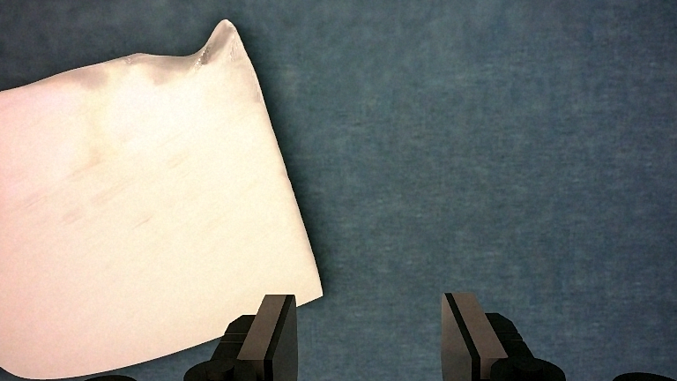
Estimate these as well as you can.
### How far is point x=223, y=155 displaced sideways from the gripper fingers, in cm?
9.6 to the left

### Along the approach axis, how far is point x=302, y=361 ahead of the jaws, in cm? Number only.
33.9

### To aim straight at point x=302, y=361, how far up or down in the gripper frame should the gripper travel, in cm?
17.1 down

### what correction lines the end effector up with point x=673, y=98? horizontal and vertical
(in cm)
22.4 to the right, 3.5 up

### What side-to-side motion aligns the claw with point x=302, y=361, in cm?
4.5 to the left

